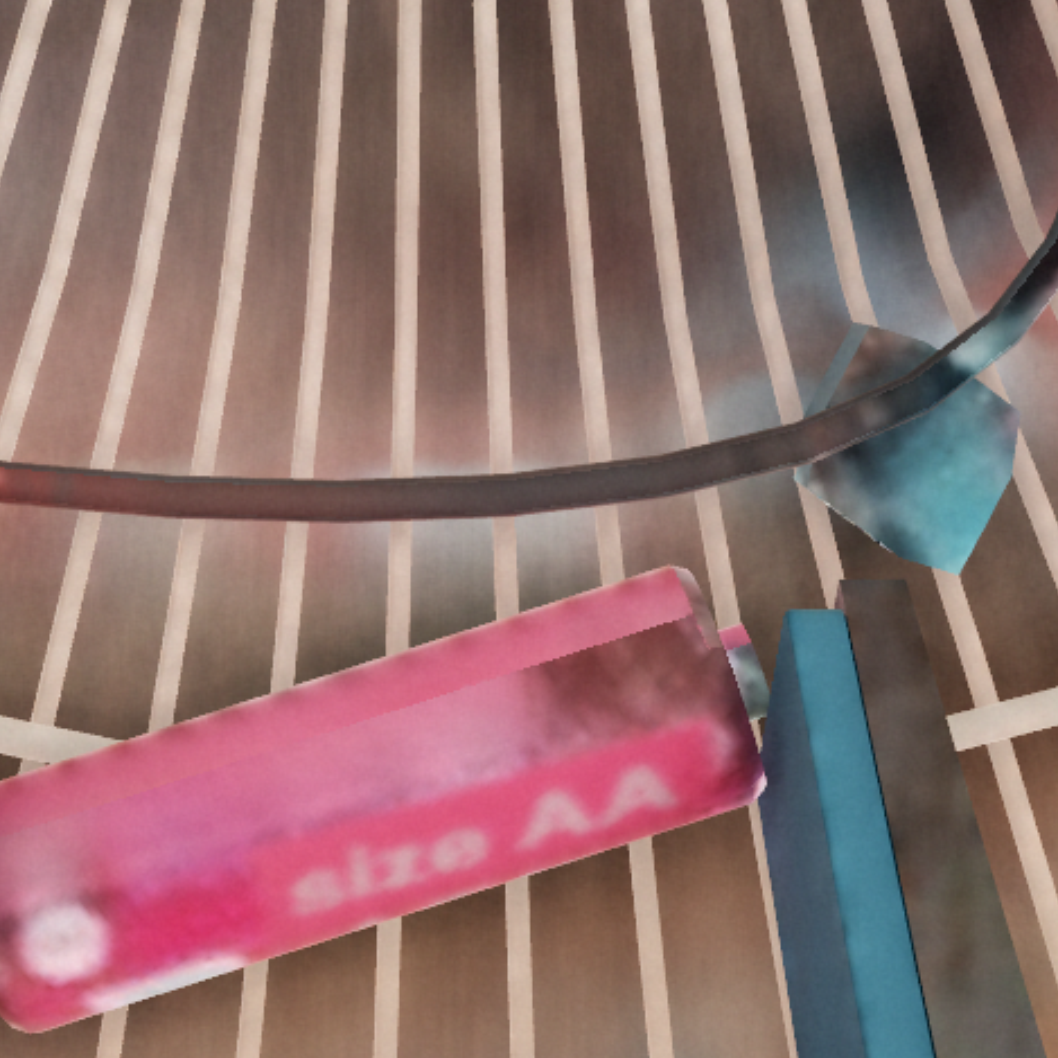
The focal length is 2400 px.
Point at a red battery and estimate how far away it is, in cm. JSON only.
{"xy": [368, 833], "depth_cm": 13.1}
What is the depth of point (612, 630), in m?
0.133
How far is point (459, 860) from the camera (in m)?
0.132
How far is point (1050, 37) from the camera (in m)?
0.149
